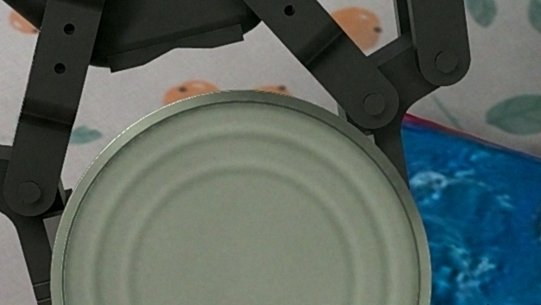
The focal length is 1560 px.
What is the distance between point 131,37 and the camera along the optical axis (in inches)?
13.81

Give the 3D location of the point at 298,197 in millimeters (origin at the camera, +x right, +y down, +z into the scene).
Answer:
(5, 8, 272)

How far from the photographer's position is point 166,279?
27.0cm

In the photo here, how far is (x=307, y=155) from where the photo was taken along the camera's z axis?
0.272 metres

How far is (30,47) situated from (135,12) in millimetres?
282

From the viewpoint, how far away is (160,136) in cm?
27.1

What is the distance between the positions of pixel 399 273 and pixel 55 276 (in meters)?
0.060

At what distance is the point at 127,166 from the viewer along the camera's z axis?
0.887 feet

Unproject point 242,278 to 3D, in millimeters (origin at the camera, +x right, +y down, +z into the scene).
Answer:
(-5, 22, 271)

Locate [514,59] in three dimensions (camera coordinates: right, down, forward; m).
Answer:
(0.097, -0.037, 0.623)

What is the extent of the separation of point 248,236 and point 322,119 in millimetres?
24

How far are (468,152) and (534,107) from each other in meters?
0.051

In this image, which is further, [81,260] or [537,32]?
[537,32]

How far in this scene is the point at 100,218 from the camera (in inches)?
10.63

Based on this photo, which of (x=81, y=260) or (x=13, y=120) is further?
(x=13, y=120)

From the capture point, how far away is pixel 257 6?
0.346 m

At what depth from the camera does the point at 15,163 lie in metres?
0.353

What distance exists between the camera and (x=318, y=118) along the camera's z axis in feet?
0.891

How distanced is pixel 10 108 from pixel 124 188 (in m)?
0.342
